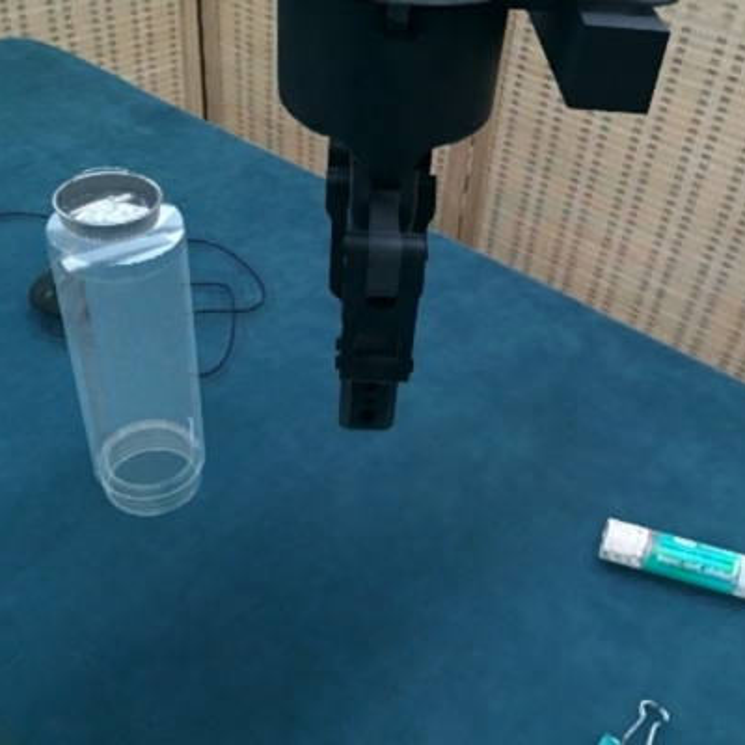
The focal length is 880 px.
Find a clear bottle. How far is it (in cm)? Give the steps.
Pixel: (133, 360)
Endpoints: (72, 369), (197, 354)
Apparent span = sqrt((197 - 72)**2 + (369 - 354)**2) = 126 px
True span ~ 6.5 cm
Depth = focal length * true span / apparent span = 880 * 6.5 / 126 = 45.4 cm
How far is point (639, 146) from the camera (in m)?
1.005
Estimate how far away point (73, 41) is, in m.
1.192
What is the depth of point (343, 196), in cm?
30.8
